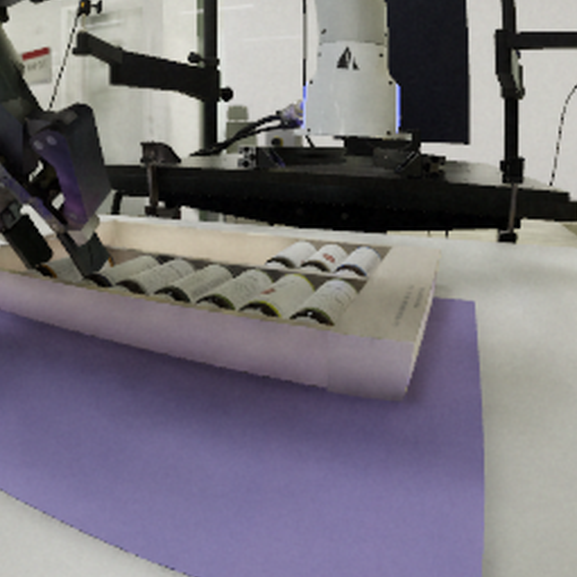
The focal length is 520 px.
the light wooden tray at (279, 347) distance to camera: 219 mm
deeper of the spot at (270, 535) and the spot at (236, 474): the spot at (236, 474)
depth at the purple mat at (342, 478): 159 mm
the spot at (277, 143) distance from lens: 1152 mm
